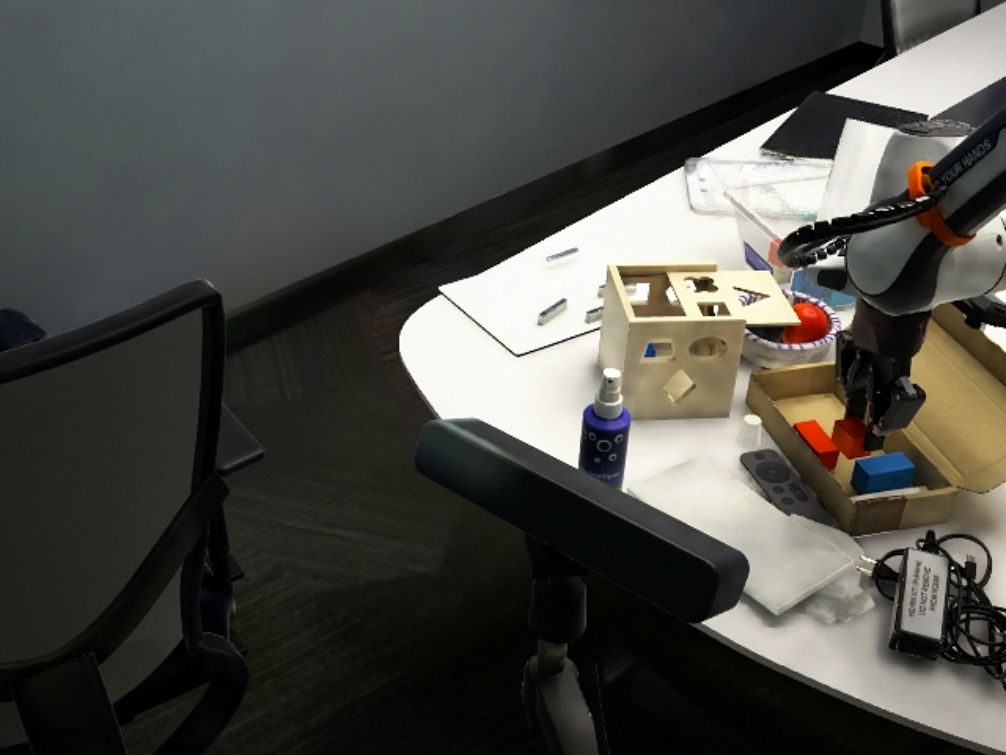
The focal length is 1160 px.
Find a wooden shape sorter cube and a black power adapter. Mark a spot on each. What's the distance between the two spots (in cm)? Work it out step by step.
Wooden shape sorter cube: at (671, 386), depth ≈ 146.2 cm
Black power adapter: at (917, 596), depth ≈ 112.2 cm
Gap in the image plane ≈ 27.5 cm
Depth gap = 146.2 − 112.2 = 34.0 cm
Straight-line distance = √(gap in the image plane² + depth gap²) = √(27.5² + 34.0²) = 43.7 cm
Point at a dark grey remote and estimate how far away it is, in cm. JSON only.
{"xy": [774, 478], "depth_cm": 131.1}
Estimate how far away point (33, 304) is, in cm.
246.9
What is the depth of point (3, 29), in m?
2.179
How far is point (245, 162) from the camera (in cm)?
272.9
